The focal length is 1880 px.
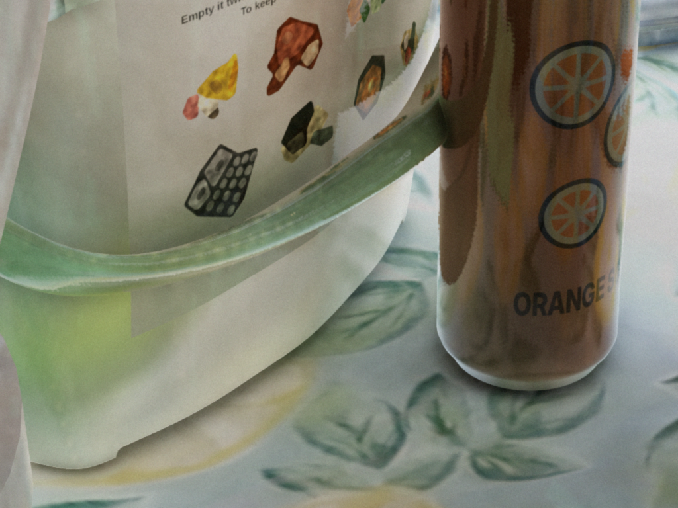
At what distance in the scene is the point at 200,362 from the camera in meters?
0.561

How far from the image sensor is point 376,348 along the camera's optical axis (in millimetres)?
607

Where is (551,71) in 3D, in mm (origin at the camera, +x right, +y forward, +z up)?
(59, 519, 51)

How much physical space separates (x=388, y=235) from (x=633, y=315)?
0.088m

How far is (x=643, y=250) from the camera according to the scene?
65.4cm

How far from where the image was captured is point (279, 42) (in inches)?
20.47

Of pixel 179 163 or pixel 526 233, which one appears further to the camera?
pixel 526 233

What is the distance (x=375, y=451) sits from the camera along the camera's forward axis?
1.842 feet

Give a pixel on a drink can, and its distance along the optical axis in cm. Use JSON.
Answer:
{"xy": [549, 255], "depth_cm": 55.1}

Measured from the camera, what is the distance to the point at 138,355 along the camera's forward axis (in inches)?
21.28

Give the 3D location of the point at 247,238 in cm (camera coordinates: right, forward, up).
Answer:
(-2.4, 50.0, 0.4)

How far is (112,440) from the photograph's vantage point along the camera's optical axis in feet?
1.818

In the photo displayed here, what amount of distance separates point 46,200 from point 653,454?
0.197 metres

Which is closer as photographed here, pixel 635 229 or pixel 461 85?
pixel 461 85

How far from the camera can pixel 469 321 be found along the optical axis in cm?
57.3

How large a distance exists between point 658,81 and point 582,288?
22.5cm

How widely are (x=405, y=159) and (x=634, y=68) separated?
0.235 ft

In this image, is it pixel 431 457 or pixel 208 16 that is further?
pixel 431 457
